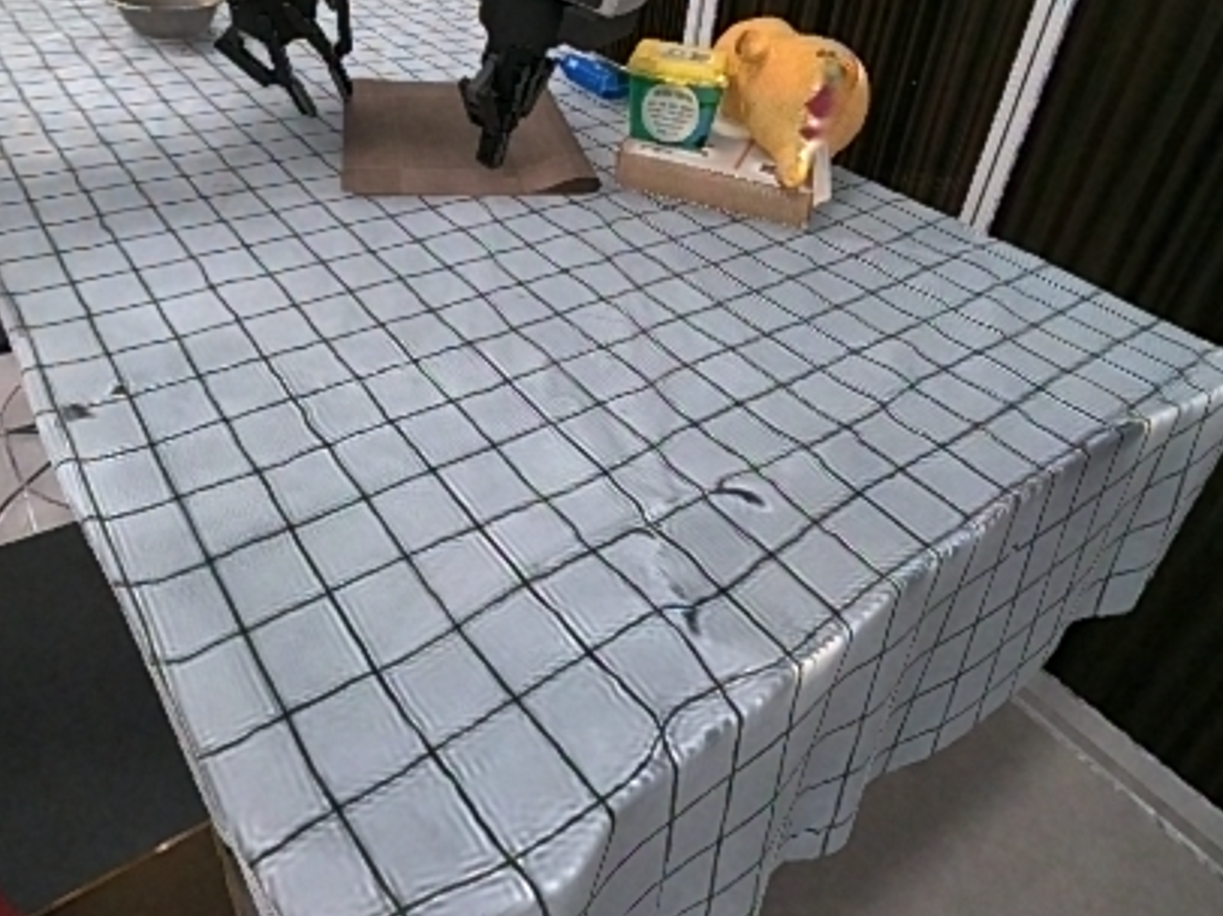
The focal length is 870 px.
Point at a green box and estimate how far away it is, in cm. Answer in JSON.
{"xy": [670, 109], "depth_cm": 76.8}
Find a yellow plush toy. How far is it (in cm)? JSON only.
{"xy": [790, 85], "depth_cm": 70.4}
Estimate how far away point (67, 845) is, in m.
0.826
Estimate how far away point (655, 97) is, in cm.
76.3
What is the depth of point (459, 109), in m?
0.914
